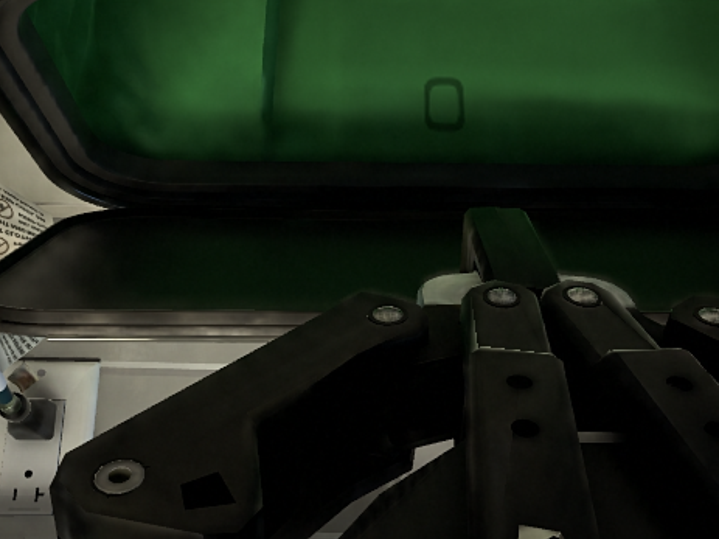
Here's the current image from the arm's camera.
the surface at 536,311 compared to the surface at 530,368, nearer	surface at 530,368
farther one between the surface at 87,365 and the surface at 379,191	surface at 87,365
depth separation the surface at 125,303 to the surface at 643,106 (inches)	4
